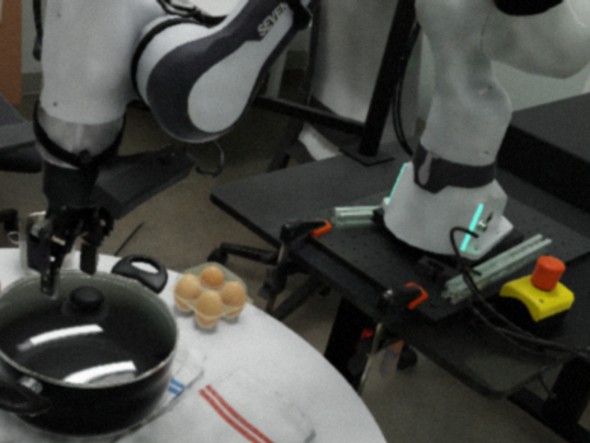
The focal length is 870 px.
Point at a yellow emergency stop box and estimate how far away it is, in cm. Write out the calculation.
Pixel: (530, 301)
Edges: (517, 279), (566, 312)
Size in pixels = √((566 − 517)² + (312 − 279)²) = 59 px
Real size ≈ 8.5 cm
Depth = focal length × real size ÷ size in pixels = 870 × 8.5 ÷ 59 = 125.3 cm
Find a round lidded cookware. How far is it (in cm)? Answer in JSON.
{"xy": [108, 322], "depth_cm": 107.8}
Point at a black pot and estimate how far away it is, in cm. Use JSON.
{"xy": [47, 416], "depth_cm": 103.9}
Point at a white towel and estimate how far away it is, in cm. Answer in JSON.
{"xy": [224, 410], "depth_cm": 116.1}
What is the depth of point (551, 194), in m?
1.640
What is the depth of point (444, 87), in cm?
120.7
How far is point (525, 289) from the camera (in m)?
1.221
